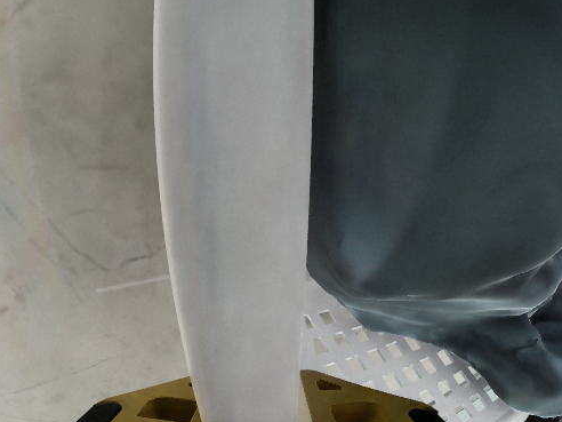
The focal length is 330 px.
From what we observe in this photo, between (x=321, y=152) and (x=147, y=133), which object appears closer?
(x=321, y=152)

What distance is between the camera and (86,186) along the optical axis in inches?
4.51

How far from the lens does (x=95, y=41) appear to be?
0.324ft

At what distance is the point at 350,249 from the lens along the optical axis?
4.1cm

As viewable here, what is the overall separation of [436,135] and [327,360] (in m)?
0.125

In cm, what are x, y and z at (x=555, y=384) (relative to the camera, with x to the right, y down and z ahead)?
(10.7, 6.6, 8.6)

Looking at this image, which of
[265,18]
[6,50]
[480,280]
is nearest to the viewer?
[265,18]

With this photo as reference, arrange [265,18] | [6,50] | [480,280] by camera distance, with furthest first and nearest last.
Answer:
[6,50] → [480,280] → [265,18]

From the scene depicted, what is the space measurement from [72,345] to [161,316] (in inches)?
1.97

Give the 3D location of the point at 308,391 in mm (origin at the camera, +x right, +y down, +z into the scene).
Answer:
(7, 41, 68)

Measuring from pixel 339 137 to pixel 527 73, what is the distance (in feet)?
0.065

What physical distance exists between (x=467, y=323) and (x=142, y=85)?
14.8 cm

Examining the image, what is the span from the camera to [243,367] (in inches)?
1.26

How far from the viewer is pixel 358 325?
149mm

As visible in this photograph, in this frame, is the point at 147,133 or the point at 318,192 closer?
the point at 318,192

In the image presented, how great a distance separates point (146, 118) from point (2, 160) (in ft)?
0.205

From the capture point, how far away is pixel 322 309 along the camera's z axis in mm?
155

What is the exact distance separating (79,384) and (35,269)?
7.2 centimetres

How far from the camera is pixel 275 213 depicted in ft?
0.090

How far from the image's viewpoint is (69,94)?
10.1cm

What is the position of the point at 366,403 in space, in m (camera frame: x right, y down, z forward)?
(0.019, 0.041, 0.063)

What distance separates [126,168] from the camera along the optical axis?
0.119 meters
